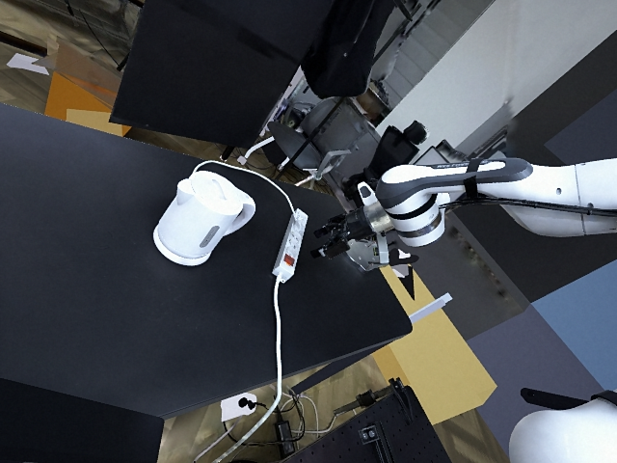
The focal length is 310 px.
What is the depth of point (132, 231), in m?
0.658
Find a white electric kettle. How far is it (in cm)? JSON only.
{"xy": [177, 230], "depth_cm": 62.8}
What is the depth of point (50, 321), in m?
0.468
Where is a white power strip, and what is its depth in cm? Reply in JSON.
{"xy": [288, 246], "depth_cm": 91.2}
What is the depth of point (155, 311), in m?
0.580
